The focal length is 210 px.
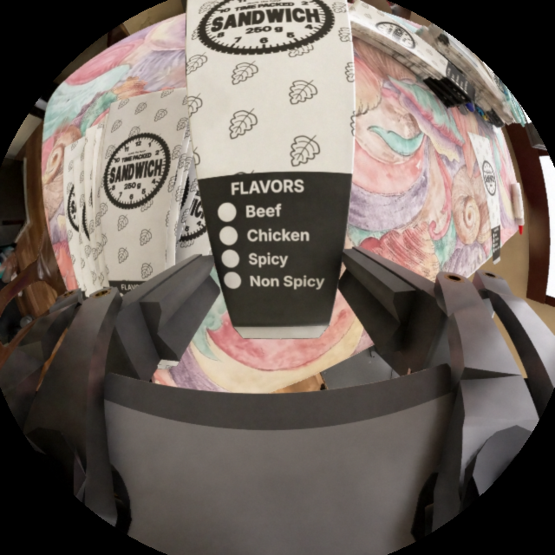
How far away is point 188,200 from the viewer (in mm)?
181

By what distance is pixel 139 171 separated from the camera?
0.148m

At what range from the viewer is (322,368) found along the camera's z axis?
0.258 meters

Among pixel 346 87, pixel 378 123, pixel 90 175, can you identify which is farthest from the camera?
pixel 378 123

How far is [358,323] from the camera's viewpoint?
0.822 feet

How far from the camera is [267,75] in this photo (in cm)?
6.5

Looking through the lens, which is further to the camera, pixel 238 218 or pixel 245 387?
pixel 245 387

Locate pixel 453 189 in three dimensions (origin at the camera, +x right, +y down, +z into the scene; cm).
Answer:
(29.1, -14.6, 23.0)

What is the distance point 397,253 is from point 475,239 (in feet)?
0.758

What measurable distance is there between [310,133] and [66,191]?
30.3 centimetres

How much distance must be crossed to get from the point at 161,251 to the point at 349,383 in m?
0.790

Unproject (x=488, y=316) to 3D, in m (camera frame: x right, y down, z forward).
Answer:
(0.036, 0.007, 0.021)

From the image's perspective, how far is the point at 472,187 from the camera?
0.235 m

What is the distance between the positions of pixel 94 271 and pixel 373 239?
1.113 feet

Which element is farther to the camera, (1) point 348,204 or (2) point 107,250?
(2) point 107,250

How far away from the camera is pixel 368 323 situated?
66 mm

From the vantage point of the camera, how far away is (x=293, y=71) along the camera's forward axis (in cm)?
6.3
